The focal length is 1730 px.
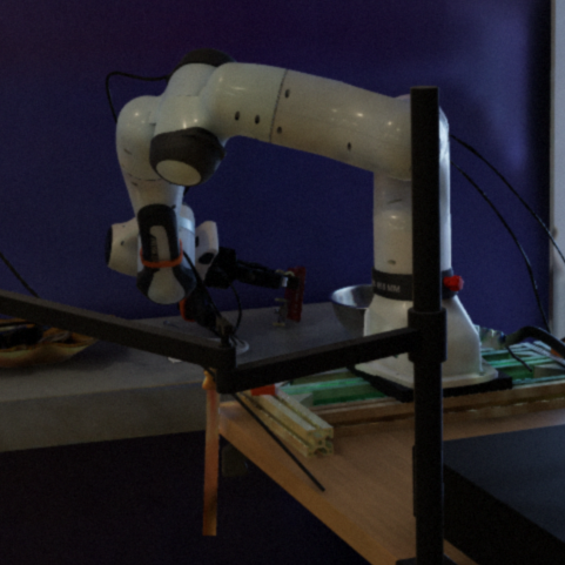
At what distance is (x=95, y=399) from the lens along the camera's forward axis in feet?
8.961

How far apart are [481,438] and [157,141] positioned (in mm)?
730

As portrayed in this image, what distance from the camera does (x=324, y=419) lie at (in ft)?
7.771

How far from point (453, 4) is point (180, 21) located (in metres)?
0.535

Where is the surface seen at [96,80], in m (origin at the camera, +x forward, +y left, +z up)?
(3.083, 0.333, 0.362)

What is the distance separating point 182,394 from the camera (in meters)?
2.770

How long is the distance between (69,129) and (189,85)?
0.592 meters

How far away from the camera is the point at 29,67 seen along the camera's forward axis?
304.1 cm

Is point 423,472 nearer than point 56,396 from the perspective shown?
Yes

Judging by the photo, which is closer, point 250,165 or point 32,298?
point 32,298

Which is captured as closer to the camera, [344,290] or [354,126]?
[354,126]

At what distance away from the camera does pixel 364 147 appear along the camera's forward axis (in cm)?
241.6

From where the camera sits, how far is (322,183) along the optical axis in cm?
325.9

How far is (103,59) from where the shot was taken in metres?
3.079

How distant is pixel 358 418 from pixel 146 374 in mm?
545

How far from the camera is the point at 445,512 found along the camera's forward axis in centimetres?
198.1

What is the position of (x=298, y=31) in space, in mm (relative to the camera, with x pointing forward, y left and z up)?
(3181, -31, 464)

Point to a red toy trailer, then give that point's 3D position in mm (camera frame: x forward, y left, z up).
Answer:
(288, 313), at (3105, -10, -55)
